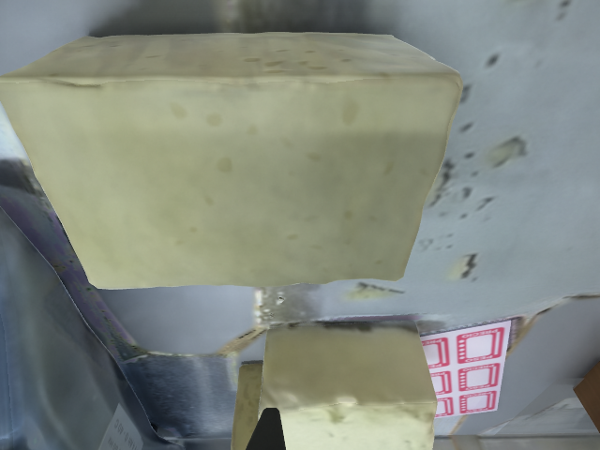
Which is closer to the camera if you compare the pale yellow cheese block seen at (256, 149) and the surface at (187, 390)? the pale yellow cheese block seen at (256, 149)
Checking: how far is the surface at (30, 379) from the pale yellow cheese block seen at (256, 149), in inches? 6.2 in
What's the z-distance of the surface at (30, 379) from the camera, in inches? 5.9 in
